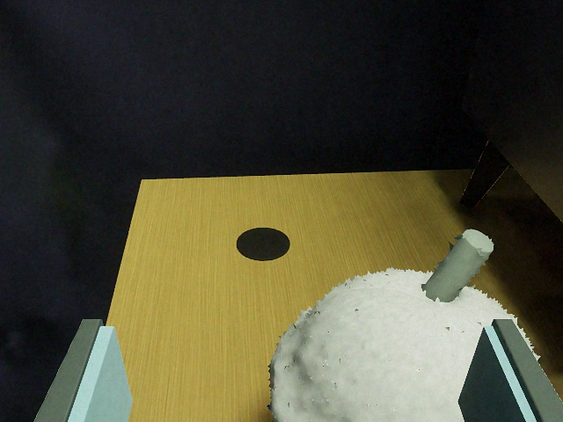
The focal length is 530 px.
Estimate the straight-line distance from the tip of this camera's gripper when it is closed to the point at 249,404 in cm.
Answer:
30.0

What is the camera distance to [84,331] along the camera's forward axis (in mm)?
114

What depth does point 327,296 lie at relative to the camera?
27.9cm

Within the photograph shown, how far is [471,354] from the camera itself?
228mm

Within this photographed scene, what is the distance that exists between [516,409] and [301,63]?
24.32 inches

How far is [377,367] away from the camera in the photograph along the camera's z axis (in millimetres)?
229

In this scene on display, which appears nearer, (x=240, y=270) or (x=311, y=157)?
(x=240, y=270)

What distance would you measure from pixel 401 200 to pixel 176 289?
302 millimetres

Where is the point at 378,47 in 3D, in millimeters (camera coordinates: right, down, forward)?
(126, -212, 689)

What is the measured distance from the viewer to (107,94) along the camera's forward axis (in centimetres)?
69.2

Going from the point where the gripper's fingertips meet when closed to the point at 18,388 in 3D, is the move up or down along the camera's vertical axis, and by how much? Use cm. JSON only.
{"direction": "down", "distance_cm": 27.8}

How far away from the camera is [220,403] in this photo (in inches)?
15.89

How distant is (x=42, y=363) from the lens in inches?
35.20

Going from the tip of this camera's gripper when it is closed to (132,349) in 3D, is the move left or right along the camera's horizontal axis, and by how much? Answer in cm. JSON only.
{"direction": "left", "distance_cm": 13.1}

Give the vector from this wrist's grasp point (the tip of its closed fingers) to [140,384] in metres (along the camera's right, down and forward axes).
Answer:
(-0.116, 0.101, 0.289)

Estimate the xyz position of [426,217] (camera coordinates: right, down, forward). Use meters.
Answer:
(0.170, 0.008, 0.624)

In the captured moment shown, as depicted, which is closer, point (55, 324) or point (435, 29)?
point (435, 29)

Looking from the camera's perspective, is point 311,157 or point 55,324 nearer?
point 311,157

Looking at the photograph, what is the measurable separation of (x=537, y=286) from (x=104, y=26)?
56.5cm

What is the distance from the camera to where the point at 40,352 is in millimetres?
880

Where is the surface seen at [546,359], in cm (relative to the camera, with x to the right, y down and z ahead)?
(22.3, 12.5, 44.9)

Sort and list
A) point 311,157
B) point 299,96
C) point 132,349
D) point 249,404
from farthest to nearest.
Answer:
point 311,157 → point 299,96 → point 132,349 → point 249,404

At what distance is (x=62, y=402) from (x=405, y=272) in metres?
0.203

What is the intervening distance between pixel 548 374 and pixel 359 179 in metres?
0.334

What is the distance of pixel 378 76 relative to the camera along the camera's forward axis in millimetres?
713

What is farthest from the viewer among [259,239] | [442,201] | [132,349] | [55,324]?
[55,324]

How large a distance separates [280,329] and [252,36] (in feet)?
1.196
